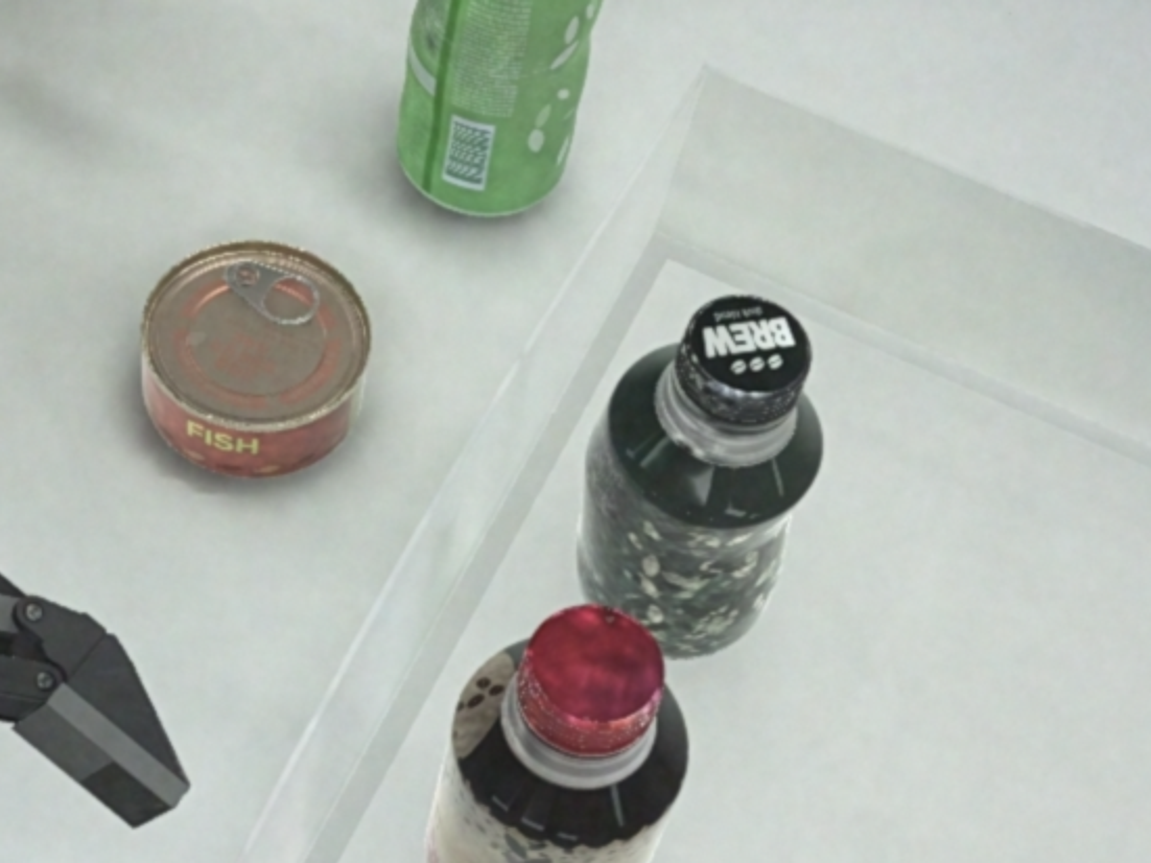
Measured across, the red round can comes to 74 millimetres.
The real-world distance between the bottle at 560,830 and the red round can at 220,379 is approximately 220 millimetres.
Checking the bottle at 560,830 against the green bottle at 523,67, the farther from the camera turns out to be the green bottle.
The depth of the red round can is 783 millimetres.
